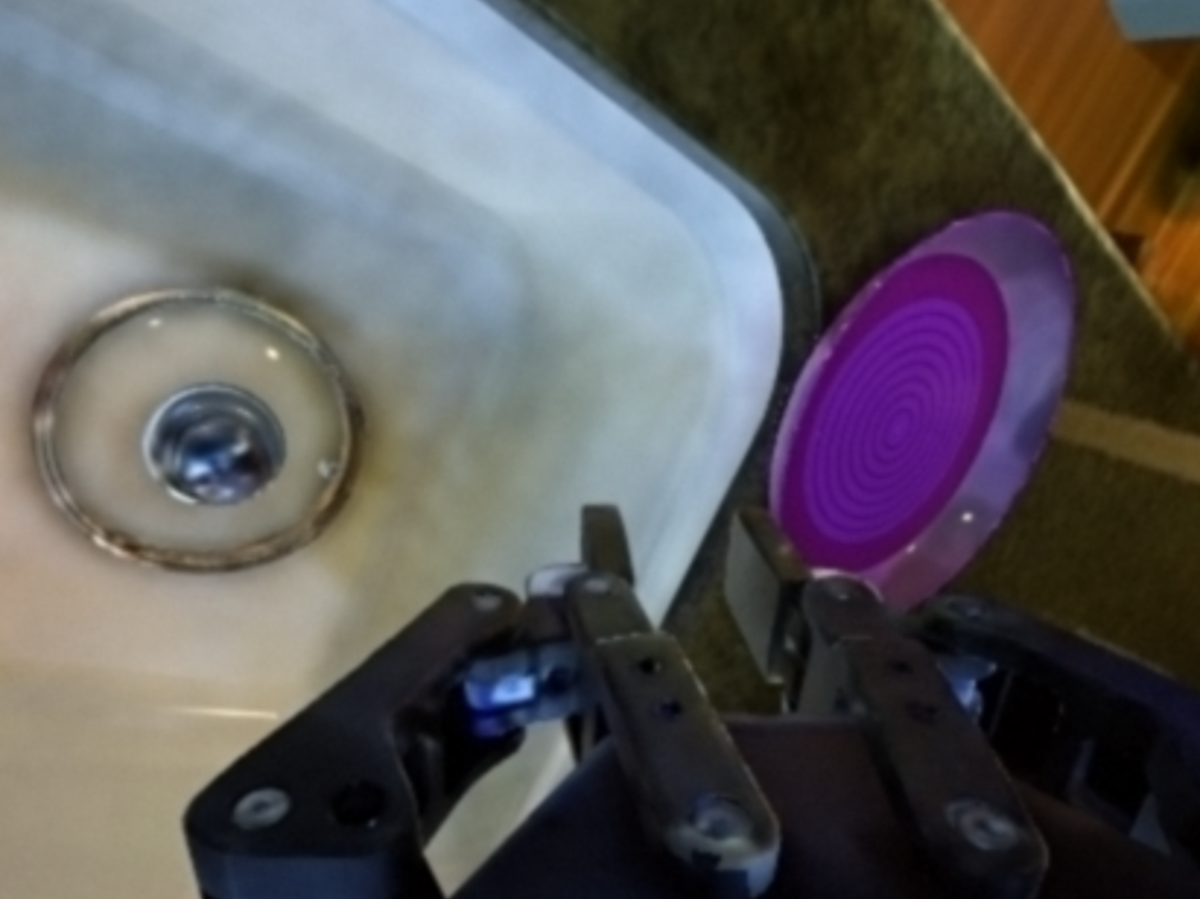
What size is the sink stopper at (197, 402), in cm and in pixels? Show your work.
Actual size ≈ 15.4 cm
Opposite edges: (197, 286), (197, 574)
Apparent size = 574 − 286 = 288 px
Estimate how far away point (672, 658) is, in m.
0.098
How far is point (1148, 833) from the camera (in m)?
0.094
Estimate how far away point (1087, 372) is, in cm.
42.0
